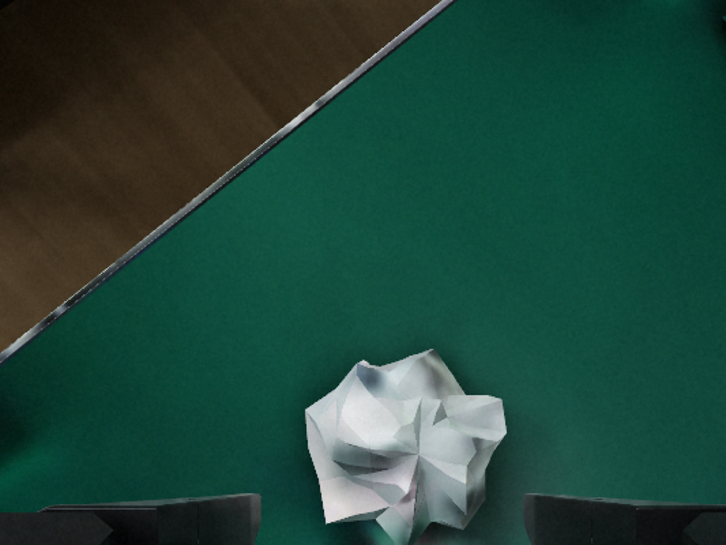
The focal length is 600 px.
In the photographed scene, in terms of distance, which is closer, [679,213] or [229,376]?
[229,376]

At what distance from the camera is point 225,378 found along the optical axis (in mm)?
264

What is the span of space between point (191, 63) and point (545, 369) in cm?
82.5

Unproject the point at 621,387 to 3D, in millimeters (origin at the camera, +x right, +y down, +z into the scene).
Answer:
(136, 61, 309)

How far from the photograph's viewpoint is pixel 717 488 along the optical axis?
0.325 meters

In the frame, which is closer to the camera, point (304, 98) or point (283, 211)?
point (283, 211)

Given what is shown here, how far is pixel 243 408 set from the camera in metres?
0.266

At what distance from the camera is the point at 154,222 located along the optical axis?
932mm

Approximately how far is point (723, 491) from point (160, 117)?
2.860 feet

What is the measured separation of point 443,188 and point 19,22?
0.868m

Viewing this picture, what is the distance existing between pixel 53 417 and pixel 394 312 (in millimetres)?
150

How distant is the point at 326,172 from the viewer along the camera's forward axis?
0.272 meters

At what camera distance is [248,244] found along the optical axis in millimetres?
265

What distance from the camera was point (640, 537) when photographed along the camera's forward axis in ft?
0.408

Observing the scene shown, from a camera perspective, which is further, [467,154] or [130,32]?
[130,32]

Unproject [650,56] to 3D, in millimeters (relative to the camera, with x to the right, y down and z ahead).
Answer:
(151, -114, 309)

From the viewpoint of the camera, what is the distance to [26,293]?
0.894 m
